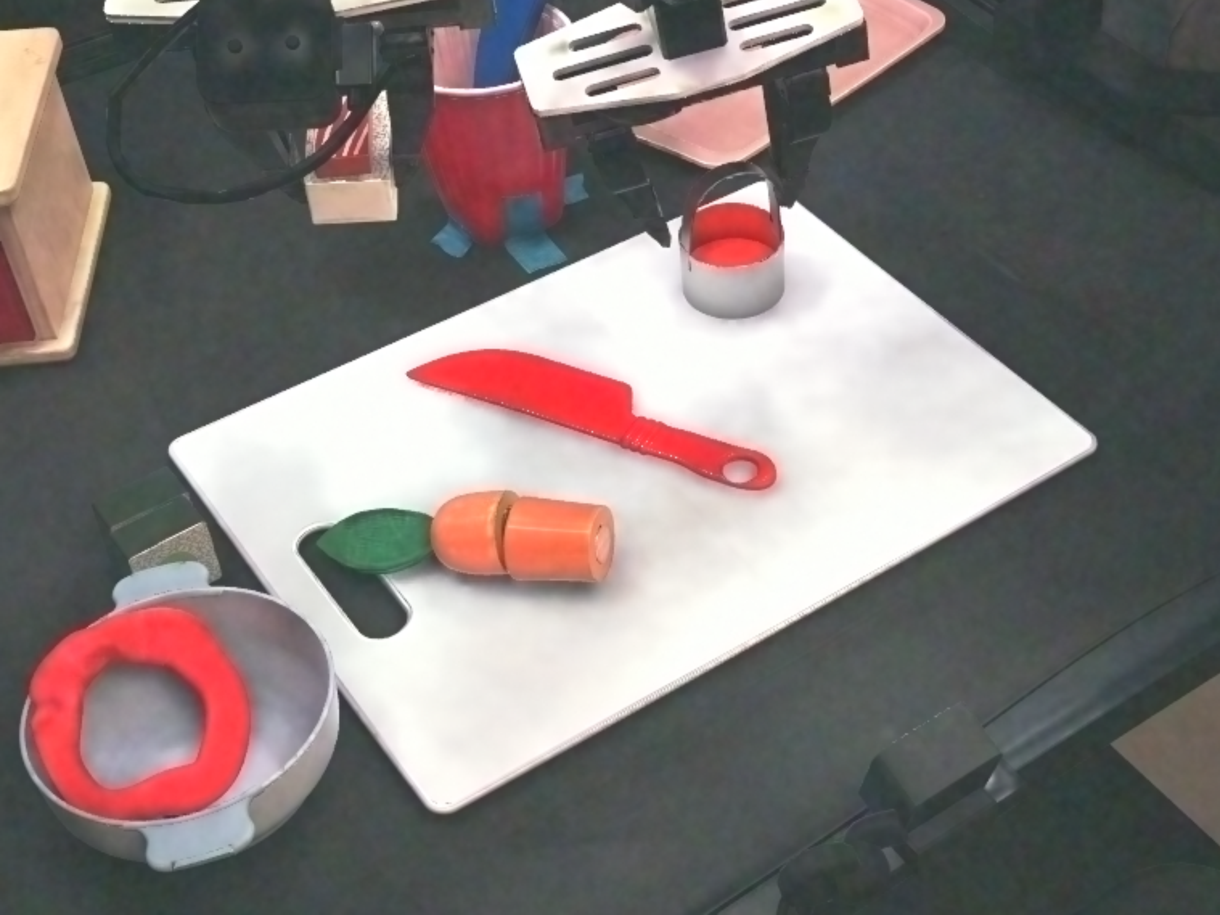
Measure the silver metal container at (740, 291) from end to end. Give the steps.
Physical span ≈ 8.2 cm
Edge pixels: (731, 162), (731, 319)
Span in the image = 319 - 162 = 157 px
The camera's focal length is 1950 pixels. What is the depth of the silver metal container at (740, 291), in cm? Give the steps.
Distance from the camera = focal length × physical span / span in the image = 1950 × 8.2 / 157 = 101.8 cm
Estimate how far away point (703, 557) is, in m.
0.880
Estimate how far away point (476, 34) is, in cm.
105.9
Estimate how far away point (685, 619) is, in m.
0.852
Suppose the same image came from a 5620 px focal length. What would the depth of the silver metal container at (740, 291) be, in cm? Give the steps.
Distance from the camera = focal length × physical span / span in the image = 5620 × 8.2 / 157 = 293.5 cm
